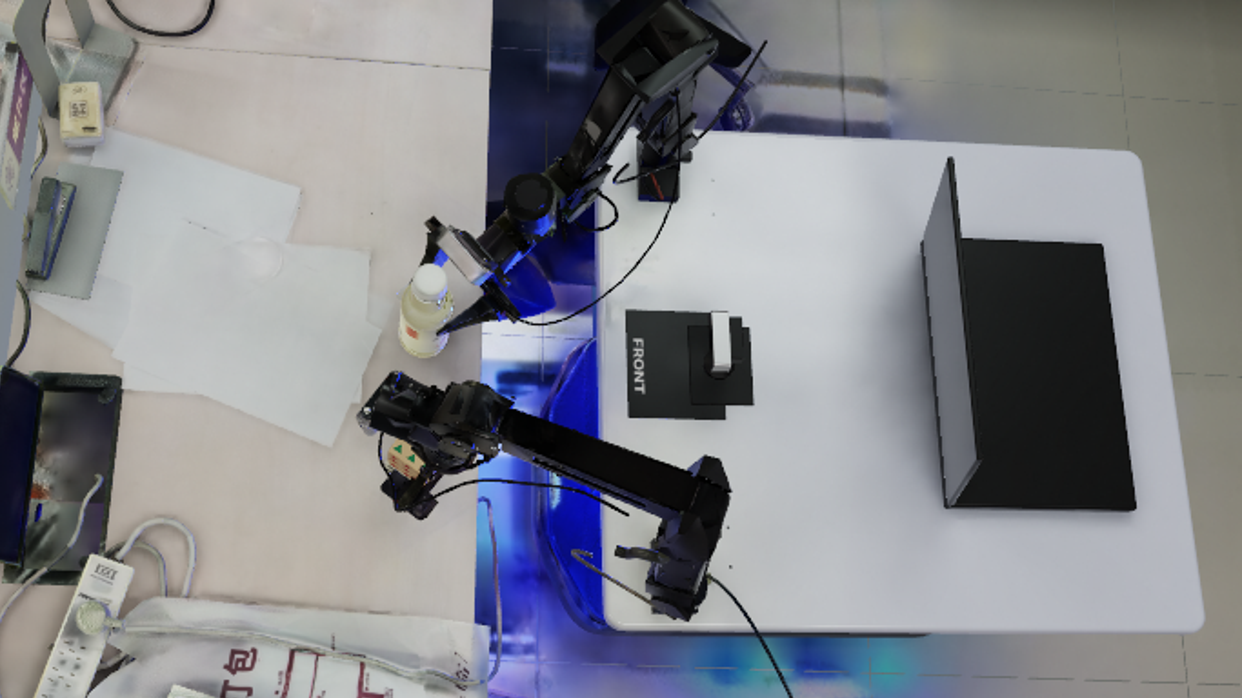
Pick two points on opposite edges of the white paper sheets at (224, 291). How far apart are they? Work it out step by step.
Physical span ≈ 37.1 cm
Endpoints: (102, 252), (378, 340)
Apparent span = √((378 - 102)² + (340 - 252)²) = 290 px
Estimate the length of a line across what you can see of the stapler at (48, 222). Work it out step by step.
Physical span ≈ 12.9 cm
Endpoints: (35, 279), (59, 181)
Apparent span = √((59 - 35)² + (279 - 181)²) = 101 px
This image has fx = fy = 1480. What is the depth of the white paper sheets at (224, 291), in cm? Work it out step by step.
Depth = focal length × physical span / apparent span = 1480 × 37.1 / 290 = 189.3 cm
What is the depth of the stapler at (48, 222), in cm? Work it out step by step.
Depth = focal length × physical span / apparent span = 1480 × 12.9 / 101 = 189.0 cm
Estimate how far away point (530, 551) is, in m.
2.611
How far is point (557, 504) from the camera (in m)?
2.505
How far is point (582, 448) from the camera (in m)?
1.420
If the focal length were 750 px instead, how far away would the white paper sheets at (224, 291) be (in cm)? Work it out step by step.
Depth = focal length × physical span / apparent span = 750 × 37.1 / 290 = 95.9 cm
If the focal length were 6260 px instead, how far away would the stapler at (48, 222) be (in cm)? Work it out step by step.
Depth = focal length × physical span / apparent span = 6260 × 12.9 / 101 = 799.5 cm
